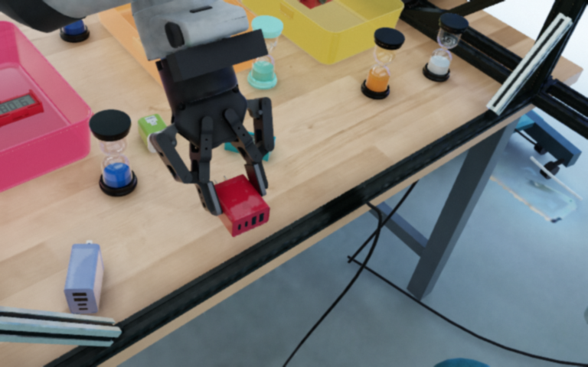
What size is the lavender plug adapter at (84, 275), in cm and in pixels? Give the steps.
Actual span ~ 7.8 cm
Endpoints: (79, 313), (89, 240)
Apparent span = sqrt((89 - 79)**2 + (313 - 240)**2) = 74 px
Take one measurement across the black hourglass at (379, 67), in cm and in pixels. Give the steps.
Actual span ~ 11.0 cm
Endpoints: (371, 98), (391, 28)
Apparent span = sqrt((391 - 371)**2 + (98 - 28)**2) = 73 px
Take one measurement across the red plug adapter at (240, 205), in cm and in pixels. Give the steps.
Actual span ~ 6.2 cm
Endpoints: (229, 178), (251, 229)
Apparent span = sqrt((251 - 229)**2 + (229 - 178)**2) = 56 px
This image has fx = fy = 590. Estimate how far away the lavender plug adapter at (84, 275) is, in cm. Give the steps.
Distance = focal length * actual span / apparent span = 590 * 7.8 / 74 = 62.2 cm
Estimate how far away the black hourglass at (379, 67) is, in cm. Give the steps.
Distance = focal length * actual span / apparent span = 590 * 11.0 / 73 = 88.9 cm
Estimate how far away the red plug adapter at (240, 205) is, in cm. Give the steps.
Distance = focal length * actual span / apparent span = 590 * 6.2 / 56 = 65.3 cm
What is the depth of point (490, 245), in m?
1.743
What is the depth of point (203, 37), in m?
0.521
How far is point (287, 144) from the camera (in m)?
0.825
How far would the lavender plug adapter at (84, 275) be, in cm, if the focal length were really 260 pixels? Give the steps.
Distance = focal length * actual span / apparent span = 260 * 7.8 / 74 = 27.4 cm
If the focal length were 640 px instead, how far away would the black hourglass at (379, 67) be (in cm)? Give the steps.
Distance = focal length * actual span / apparent span = 640 * 11.0 / 73 = 96.4 cm
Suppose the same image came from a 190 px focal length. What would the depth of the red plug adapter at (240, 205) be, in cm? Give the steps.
Distance = focal length * actual span / apparent span = 190 * 6.2 / 56 = 21.0 cm
